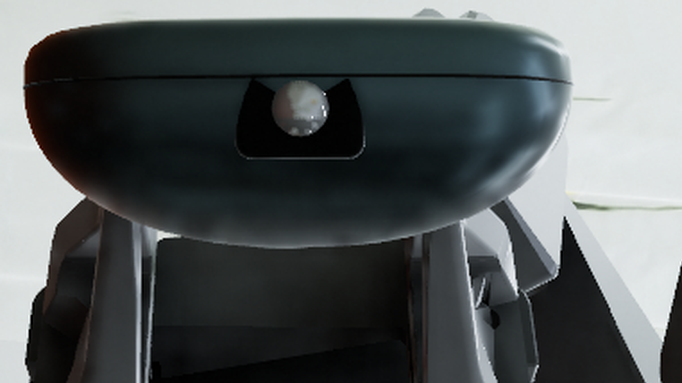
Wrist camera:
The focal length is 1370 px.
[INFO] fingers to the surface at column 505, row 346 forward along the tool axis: 9.1 cm
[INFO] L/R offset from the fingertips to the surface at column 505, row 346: right by 4.6 cm
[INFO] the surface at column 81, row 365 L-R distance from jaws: left by 2.7 cm
